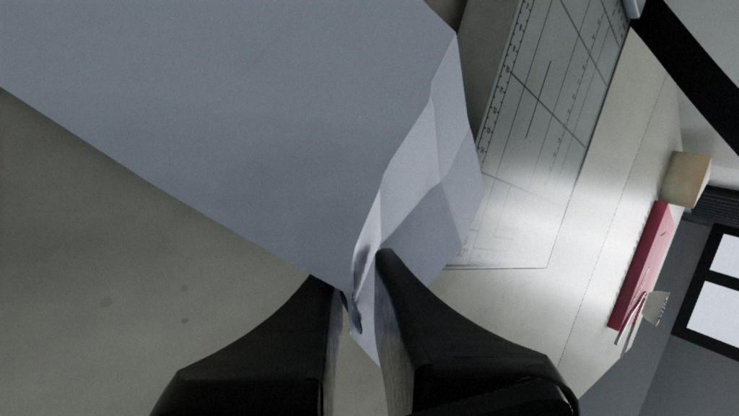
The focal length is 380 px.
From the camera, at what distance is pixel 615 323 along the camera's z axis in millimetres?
928

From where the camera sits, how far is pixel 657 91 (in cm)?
59.7

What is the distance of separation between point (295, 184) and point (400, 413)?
0.168ft

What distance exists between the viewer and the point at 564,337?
62.1 centimetres

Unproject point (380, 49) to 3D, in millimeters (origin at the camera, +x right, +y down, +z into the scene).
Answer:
(3, -47, 114)

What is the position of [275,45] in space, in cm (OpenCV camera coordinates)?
(-2.4, -4.1, 9.5)

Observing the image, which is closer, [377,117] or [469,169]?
[377,117]

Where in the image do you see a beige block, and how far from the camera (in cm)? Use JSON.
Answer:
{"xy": [682, 189], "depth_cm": 90.7}

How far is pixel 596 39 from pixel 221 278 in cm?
27.5

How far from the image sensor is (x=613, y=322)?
3.059 feet

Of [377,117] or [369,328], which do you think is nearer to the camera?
[377,117]

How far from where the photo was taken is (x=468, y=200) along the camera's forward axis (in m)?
0.178

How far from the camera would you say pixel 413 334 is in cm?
6.6

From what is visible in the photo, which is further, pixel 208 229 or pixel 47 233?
pixel 208 229

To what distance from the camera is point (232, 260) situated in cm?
14.6

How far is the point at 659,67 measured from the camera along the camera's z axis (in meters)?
0.558

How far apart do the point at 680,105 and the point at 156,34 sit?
0.991 meters

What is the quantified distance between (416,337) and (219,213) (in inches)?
1.74
